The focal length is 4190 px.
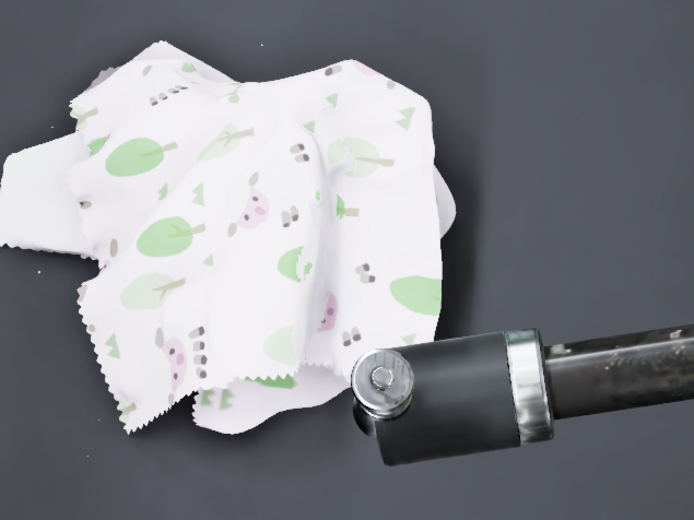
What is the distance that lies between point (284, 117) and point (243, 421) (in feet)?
0.323

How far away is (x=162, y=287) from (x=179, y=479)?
0.203 ft

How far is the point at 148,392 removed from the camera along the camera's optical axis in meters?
1.331

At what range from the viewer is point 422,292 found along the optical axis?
1332 mm

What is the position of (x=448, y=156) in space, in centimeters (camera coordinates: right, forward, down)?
(3.3, 137.2, -3.4)

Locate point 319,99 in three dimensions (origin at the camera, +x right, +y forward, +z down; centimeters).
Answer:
(-0.9, 132.4, -5.1)

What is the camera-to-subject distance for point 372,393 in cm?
108.3

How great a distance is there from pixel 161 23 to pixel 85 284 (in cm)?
9.8

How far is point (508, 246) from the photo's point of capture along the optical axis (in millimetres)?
1362

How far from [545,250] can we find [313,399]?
0.091 metres

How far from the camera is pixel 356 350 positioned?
1.334 metres

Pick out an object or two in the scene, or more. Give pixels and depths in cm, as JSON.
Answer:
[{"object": "white cloth", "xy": [232, 262], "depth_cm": 131.3}]

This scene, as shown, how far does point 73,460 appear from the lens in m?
1.341

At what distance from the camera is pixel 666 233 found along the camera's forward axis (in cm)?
136.3

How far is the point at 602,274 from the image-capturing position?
1.359m
